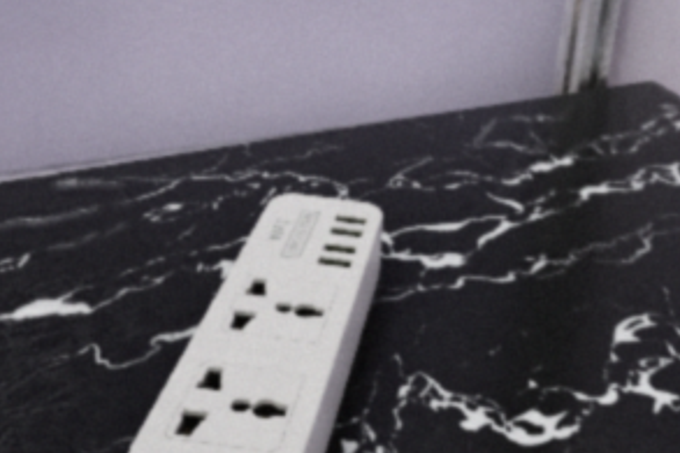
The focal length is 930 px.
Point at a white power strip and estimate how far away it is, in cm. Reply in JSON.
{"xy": [210, 435], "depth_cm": 27.0}
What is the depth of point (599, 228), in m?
0.459
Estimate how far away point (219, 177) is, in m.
0.466
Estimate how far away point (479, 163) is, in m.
0.508
